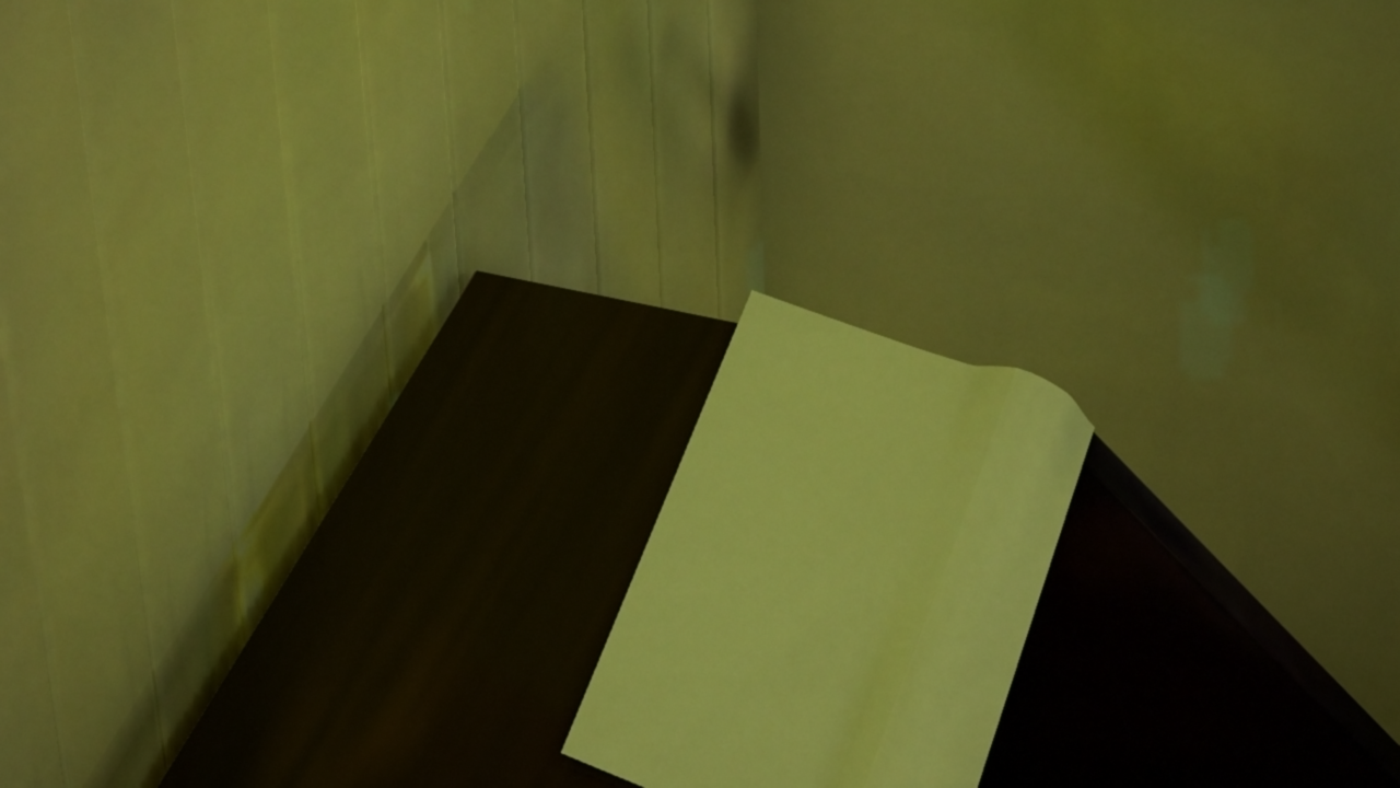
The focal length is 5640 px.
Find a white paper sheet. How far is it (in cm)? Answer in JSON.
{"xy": [852, 637], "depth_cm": 233.1}
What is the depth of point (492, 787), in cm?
227.1
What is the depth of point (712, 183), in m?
2.939
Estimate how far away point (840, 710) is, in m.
2.297
